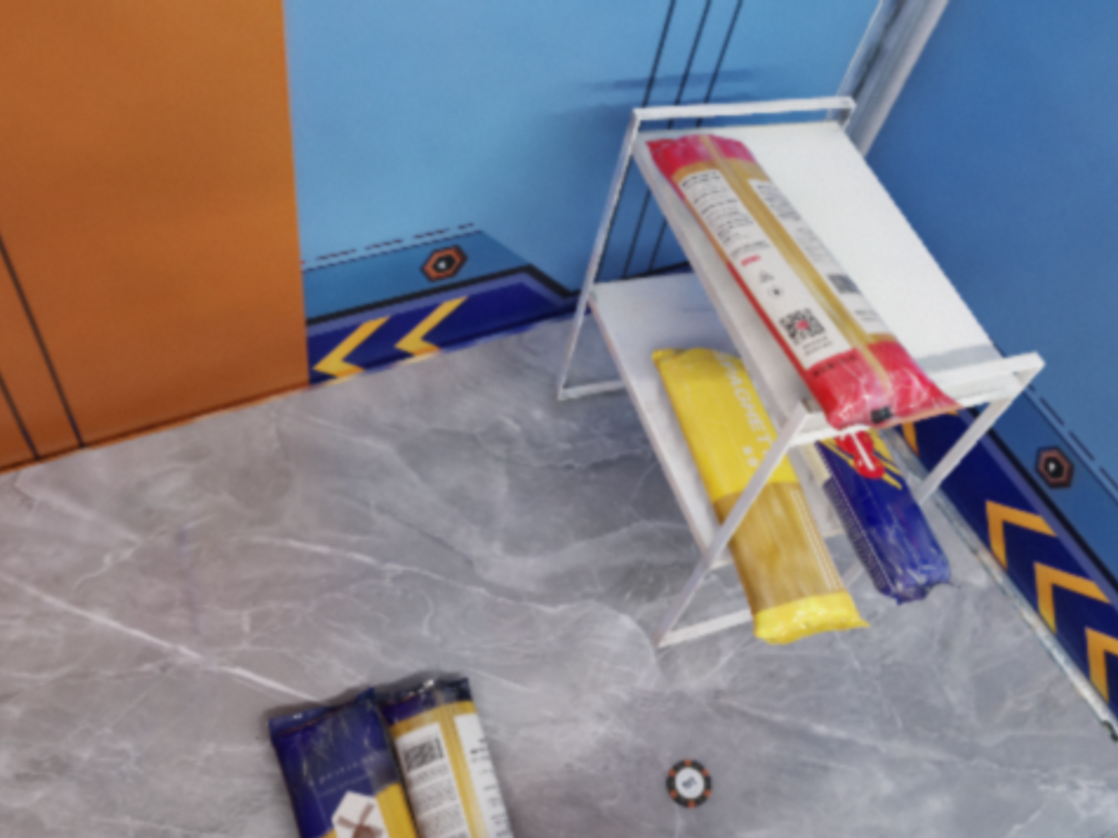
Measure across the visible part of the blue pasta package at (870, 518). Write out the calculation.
Real size ≈ 6.5 cm
Endpoints: (845, 532), (913, 496)
Apparent size = √((913 − 845)² + (532 − 496)²) = 77 px
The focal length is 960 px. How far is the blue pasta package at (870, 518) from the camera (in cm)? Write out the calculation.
Depth = focal length × real size / apparent size = 960 × 6.5 / 77 = 81.0 cm
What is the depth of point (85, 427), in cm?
84.8
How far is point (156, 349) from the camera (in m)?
0.818
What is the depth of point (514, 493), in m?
0.924
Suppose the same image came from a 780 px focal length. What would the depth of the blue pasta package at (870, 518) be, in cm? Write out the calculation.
Depth = focal length × real size / apparent size = 780 × 6.5 / 77 = 65.8 cm
